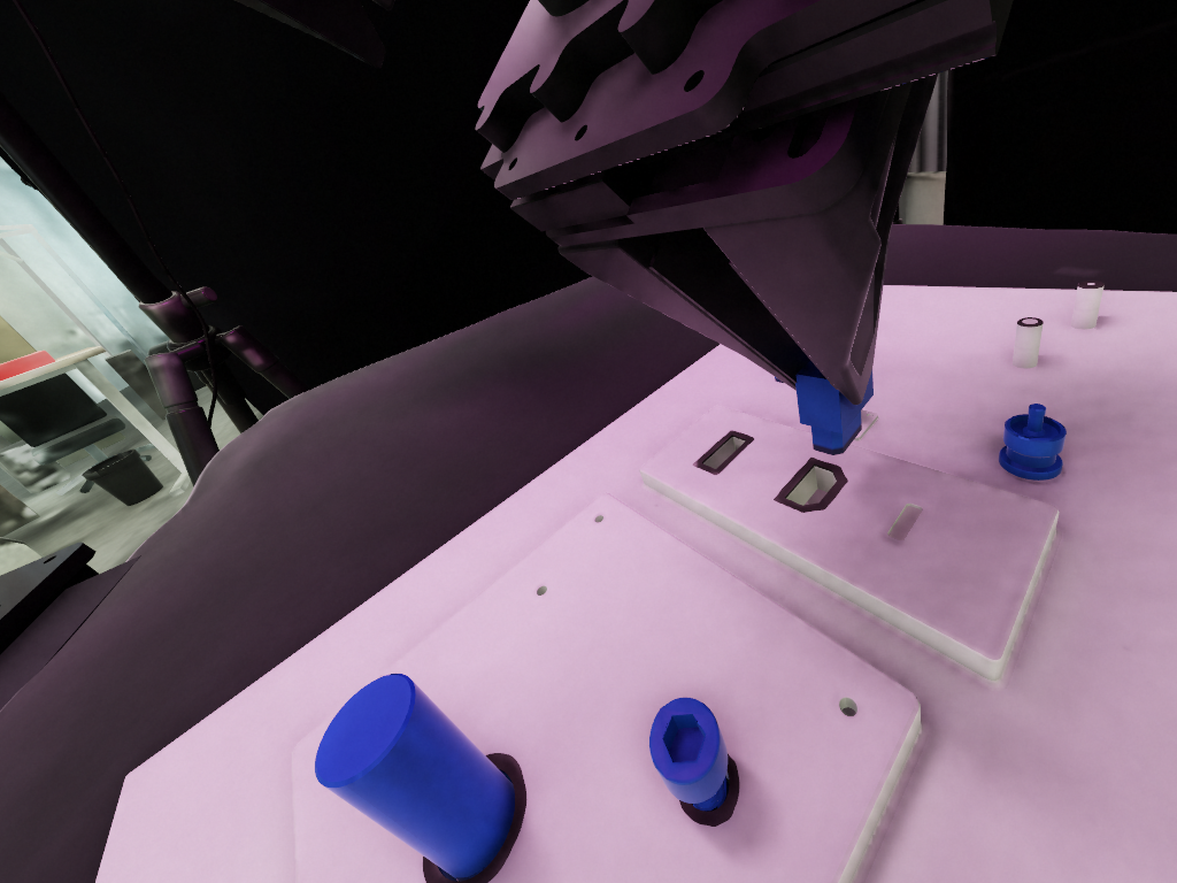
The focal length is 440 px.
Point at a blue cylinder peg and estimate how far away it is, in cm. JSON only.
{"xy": [458, 827], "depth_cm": 7.8}
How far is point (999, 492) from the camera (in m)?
0.12
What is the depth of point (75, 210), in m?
0.40
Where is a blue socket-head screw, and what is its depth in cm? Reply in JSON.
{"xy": [694, 776], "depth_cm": 7.2}
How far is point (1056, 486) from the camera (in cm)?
12.7
